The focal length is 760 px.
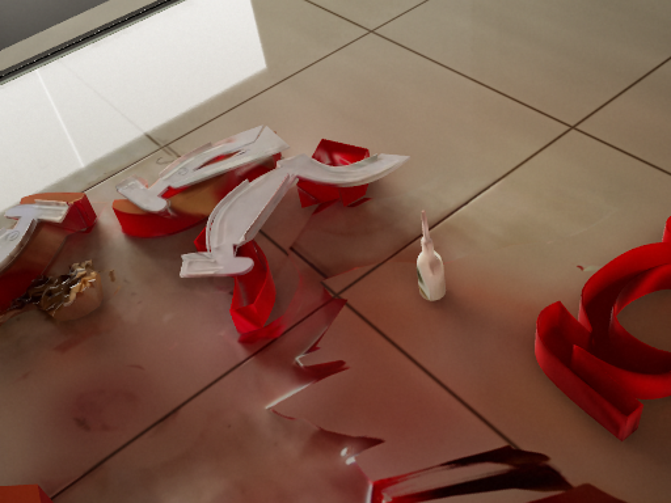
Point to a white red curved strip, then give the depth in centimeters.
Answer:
(248,210), 91.7 centimeters

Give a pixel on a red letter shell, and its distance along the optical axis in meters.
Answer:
[612, 363], 0.739 meters

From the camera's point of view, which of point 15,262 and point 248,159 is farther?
point 248,159

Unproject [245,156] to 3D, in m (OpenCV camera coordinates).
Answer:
(-0.118, -0.125, 0.996)

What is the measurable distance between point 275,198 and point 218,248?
99mm

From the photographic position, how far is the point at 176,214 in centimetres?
96.0

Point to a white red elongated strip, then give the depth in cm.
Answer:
(191, 167), 99.7 cm

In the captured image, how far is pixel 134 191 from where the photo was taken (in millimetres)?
977

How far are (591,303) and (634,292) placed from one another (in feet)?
0.145

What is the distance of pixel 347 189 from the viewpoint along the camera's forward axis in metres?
0.949

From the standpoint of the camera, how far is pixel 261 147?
1.005 meters

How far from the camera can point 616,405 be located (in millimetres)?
700

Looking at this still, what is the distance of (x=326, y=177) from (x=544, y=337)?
332 mm

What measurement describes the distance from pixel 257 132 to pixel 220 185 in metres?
0.099

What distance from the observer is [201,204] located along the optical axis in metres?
0.973

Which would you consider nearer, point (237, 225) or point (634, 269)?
point (634, 269)

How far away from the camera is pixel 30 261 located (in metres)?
0.935

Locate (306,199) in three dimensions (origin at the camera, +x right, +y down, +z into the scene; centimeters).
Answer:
(-3.8, -6.6, 96.5)

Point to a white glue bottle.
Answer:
[434,278]

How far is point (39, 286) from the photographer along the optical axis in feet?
3.016

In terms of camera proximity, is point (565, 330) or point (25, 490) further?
point (565, 330)
